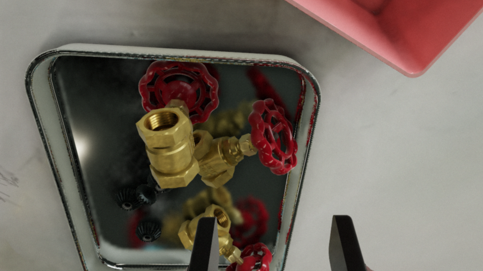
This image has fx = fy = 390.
With the gripper as reference, the black gear seen at 127,200 sits to the left.
The distance separating the spot at pixel 292,124 from the fingertips is 136 millimetres.
The left/right gap between the gripper fingers and the brass valve seen at 172,129 measures 47 millimetres left.
